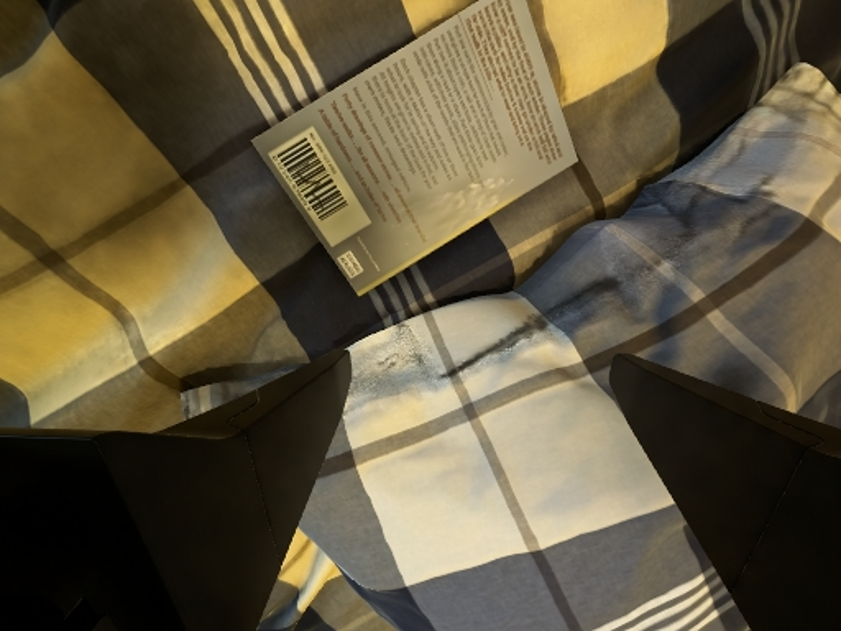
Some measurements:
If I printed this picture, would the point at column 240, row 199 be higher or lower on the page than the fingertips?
In the picture, the point at column 240, row 199 appears higher than the fingertips.
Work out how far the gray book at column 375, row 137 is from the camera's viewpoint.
Around 0.192m.
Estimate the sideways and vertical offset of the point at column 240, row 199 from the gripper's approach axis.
It's 0.133m left and 0.047m up in the gripper's frame.
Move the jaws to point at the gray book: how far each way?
Adjust 0.052m left and 0.081m up.
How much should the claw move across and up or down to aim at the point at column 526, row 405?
0.038m right and 0.062m down, roughly.
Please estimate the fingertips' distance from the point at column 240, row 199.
The point at column 240, row 199 is 0.177m away.
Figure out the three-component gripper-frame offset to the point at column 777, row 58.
0.215m right, 0.135m up and 0.197m forward.
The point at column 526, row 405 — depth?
It's about 0.189m away.
